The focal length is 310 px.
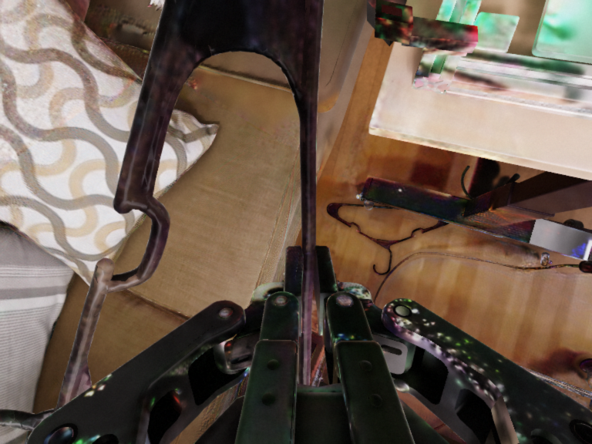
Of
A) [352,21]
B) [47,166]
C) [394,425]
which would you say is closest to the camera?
[394,425]

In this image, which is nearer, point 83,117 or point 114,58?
point 83,117

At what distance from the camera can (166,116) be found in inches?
4.03

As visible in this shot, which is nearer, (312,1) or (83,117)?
(312,1)

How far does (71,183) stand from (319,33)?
2.081ft

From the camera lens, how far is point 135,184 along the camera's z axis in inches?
4.26

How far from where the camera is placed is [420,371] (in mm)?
106

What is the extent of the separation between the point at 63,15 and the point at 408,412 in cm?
76.4

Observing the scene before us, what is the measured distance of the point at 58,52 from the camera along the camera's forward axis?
0.543 m

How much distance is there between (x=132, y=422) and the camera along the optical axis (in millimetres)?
70

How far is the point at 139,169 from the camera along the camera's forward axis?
10.7 centimetres

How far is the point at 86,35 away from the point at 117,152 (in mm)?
216

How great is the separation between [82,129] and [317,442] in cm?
66.7

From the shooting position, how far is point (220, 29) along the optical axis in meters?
0.097

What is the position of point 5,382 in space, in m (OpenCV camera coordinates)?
(-0.649, 0.359, 0.694)

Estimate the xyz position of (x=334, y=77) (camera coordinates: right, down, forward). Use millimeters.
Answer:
(85, -323, 695)

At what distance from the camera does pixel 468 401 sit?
93mm
